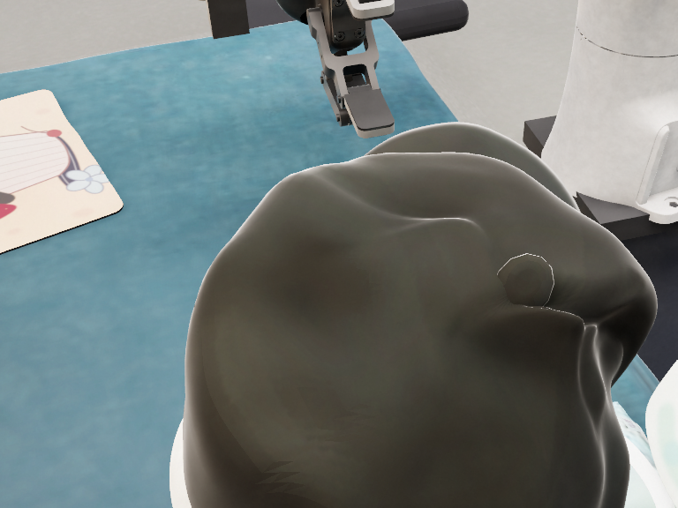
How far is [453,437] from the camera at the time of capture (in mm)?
296

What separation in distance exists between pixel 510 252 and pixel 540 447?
65mm

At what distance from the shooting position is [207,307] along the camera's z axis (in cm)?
32.0

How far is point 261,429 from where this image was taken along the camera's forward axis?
0.298 meters

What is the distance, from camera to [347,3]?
493 mm

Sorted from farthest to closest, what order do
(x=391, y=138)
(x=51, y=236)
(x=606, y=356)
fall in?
(x=51, y=236)
(x=391, y=138)
(x=606, y=356)

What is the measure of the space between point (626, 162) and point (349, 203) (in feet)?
1.744

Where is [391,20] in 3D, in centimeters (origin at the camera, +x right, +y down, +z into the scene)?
(9.7, -43.3, 172.2)

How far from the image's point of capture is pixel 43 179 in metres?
0.917

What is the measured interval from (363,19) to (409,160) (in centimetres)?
15.8

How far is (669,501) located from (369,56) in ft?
1.054

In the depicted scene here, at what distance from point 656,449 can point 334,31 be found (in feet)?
1.052

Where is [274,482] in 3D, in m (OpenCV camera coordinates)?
(-0.021, 0.073, 0.295)

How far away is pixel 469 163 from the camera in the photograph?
34.9cm

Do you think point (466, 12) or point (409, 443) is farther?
point (466, 12)

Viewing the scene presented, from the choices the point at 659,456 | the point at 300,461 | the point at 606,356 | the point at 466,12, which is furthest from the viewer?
the point at 466,12

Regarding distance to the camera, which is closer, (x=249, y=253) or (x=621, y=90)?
(x=249, y=253)

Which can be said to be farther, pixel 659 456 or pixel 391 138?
pixel 659 456

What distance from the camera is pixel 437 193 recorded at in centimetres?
33.0

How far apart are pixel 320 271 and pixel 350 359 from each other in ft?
0.102

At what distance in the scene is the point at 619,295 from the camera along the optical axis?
0.318 m

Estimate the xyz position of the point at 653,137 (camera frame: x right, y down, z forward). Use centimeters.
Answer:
(25.9, -9.6, 76.4)

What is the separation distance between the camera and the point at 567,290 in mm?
306
